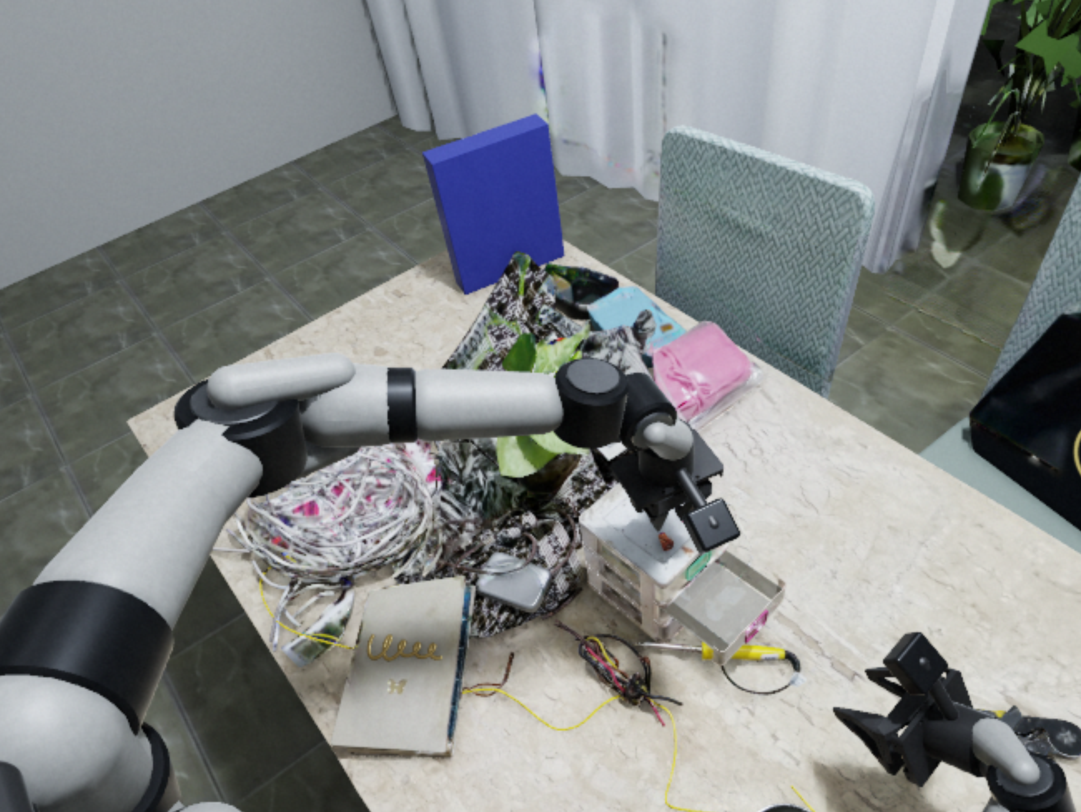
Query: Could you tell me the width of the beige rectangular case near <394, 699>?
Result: 0.5 ft
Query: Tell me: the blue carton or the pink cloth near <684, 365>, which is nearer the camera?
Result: the pink cloth
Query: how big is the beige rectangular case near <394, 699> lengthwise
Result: 0.7 ft
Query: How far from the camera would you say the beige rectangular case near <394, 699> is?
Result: 3.1 ft
